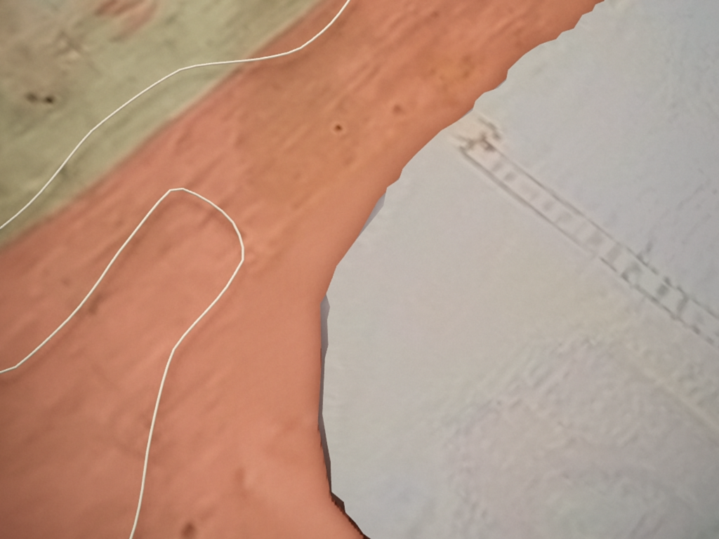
Input: Camera-to-point at column 572, row 214 range? (Unit: centimeters) Tell me briefly.
Output: Around 37.6 cm.
Input: Say whether the point at column 417, row 338 is located less than 60 cm from the camera that shot this. Return a boolean.
Output: True
Input: Is the point at column 639, row 74 more distant from the camera than 80 cm? Return a boolean.
Output: False
Input: How far is the point at column 456, row 253 away from the point at column 639, row 74? (Unit: centimeters) Tell me briefly.
Output: ~7.5 cm
Input: Tell me the distance from the camera to the point at column 471, row 314. (Unit: centimeters) Tell me briefly.
Output: Estimated at 35.5 cm.
Input: Camera distance of the point at column 541, row 172? (Unit: centimeters) Answer in a sentence.
Output: I'd estimate 37.8 cm.
Input: How far back from the lens is the point at column 456, row 253? (Unit: centimeters) Answer in a sentence.
Output: The depth is 36.0 cm.
Input: Find the distance between the point at column 477, row 205 and the camera. (Unit: centimeters) Answer in a sentence.
Output: It's 36.8 cm away.
